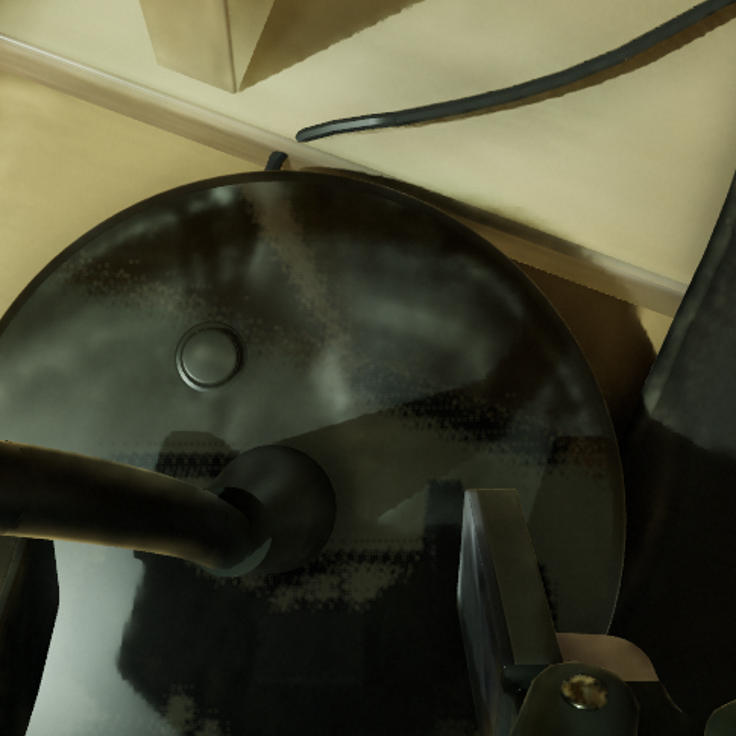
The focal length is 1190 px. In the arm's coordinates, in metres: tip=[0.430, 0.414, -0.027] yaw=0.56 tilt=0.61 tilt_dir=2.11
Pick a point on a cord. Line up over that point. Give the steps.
Cord: pixel (572, 76)
Going straight down, the gripper lands at: (261, 523)
Offset right in the picture ≈ 0.055 m
Offset up in the picture ≈ 0.079 m
Picture right, in the arm's axes = (cos(yaw), sin(yaw)) = (cos(0.56), sin(0.56)) = (0.847, 0.531)
Picture up, in the arm's axes = (-sin(yaw), cos(yaw)) = (-0.531, 0.847)
Move = offset right × picture right + offset up × picture up = 0.055 × (0.847, 0.531) + 0.079 × (-0.531, 0.847) = (0.005, 0.096) m
New position = tip + move = (0.430, 0.414) + (0.005, 0.096) = (0.435, 0.510) m
Distance to move = √(0.005² + 0.096²) = 0.096 m
Lined up already (within 0.02 m)? 0.096 ≥ 0.02, so no
